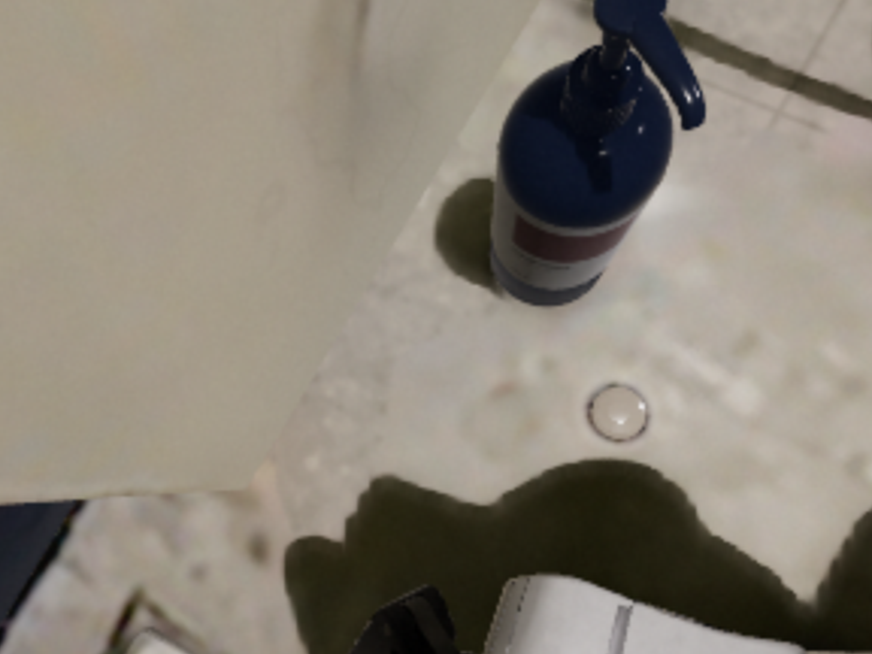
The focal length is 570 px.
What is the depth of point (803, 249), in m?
0.341
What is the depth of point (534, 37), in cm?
38.5
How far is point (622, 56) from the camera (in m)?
0.188
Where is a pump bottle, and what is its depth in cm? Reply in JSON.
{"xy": [564, 183], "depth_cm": 22.6}
